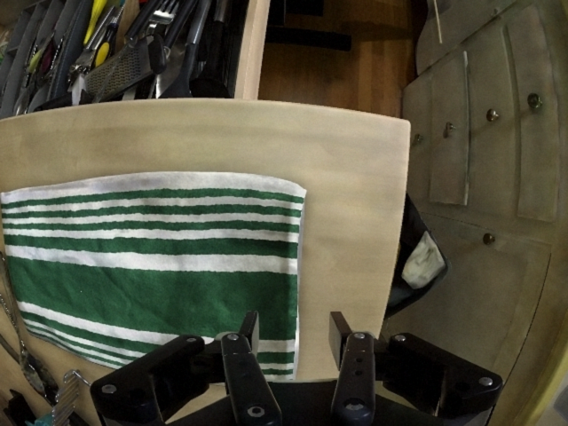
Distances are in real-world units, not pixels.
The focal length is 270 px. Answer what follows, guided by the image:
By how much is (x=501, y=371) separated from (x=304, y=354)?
51.8cm

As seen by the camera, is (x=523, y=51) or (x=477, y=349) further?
(x=477, y=349)

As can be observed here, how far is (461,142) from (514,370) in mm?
593

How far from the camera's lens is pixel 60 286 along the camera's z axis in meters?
0.19

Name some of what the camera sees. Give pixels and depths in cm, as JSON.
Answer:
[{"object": "black handled utensil", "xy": [237, 10], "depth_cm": 32.2}, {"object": "open drawer", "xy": [253, 61], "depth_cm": 29.7}, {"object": "cupboard door", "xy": [504, 358], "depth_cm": 37.2}, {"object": "kitchen drawer", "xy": [543, 175], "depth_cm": 34.1}]

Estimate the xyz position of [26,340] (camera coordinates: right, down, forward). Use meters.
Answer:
(-0.327, 0.162, 0.204)

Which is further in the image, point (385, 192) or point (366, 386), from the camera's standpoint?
point (385, 192)

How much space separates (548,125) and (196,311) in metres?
0.63

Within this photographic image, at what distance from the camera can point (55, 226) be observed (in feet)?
0.60

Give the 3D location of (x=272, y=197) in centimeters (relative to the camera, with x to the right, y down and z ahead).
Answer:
(-0.7, -1.0, 17.7)

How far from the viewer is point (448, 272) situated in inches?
21.72

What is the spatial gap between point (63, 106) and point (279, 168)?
1.284 feet

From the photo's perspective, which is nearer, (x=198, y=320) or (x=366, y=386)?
(x=366, y=386)

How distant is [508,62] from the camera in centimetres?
40.4

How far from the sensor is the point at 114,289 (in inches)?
7.37

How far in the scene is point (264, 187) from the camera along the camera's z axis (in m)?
0.18

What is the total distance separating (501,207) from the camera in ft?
1.54

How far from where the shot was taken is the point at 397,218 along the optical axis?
0.19m
